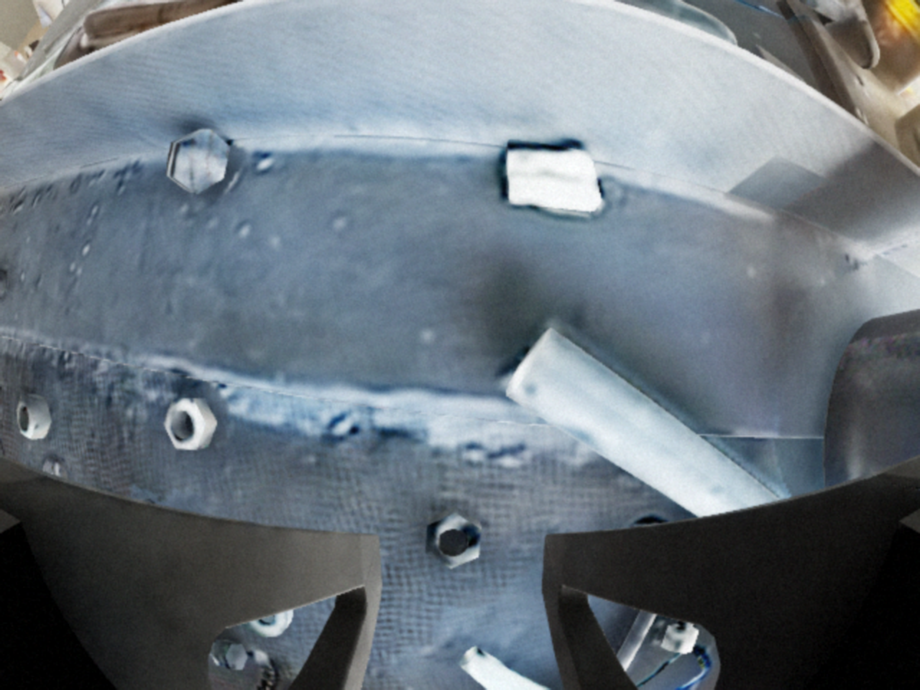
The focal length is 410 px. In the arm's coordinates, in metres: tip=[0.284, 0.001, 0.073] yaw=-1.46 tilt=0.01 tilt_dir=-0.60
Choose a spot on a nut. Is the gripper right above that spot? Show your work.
Nut: pixel (454, 555)
Where the gripper would land: (461, 536)
Error right in the image: about -0.001 m
Error up in the image: about -0.003 m
Image right, in the arm's axes = (cos(yaw), sin(yaw)) = (cos(-1.46), sin(-1.46)) = (0.111, -0.994)
Image up, in the arm's axes = (-sin(yaw), cos(yaw)) = (0.994, 0.111)
Move = error right * image right + error up * image up = -0.001 * (0.111, -0.994) + (-0.003) * (0.994, 0.111) = (-0.003, 0.001) m
Target = tip + move = (0.284, 0.001) + (-0.003, 0.001) = (0.281, 0.002) m
Distance to move = sqrt((-0.003)^2 + 0.001^2) = 0.003 m
Lined up (within 0.02 m)? 0.003 < 0.02, so yes
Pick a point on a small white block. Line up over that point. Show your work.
Small white block: pixel (536, 174)
Where the gripper would land: (461, 536)
Error right in the image: about 0.019 m
Error up in the image: about 0.091 m
Image right, in the arm's axes = (cos(yaw), sin(yaw)) = (cos(-1.46), sin(-1.46)) = (0.111, -0.994)
Image up, in the arm's axes = (-sin(yaw), cos(yaw)) = (0.994, 0.111)
Move = error right * image right + error up * image up = 0.019 * (0.111, -0.994) + 0.091 * (0.994, 0.111) = (0.093, -0.009) m
Target = tip + move = (0.284, 0.001) + (0.093, -0.009) = (0.377, -0.008) m
Distance to move = sqrt(0.093^2 + (-0.009)^2) = 0.093 m
Lined up before moving (within 0.02 m)? 0.093 >= 0.02, so no
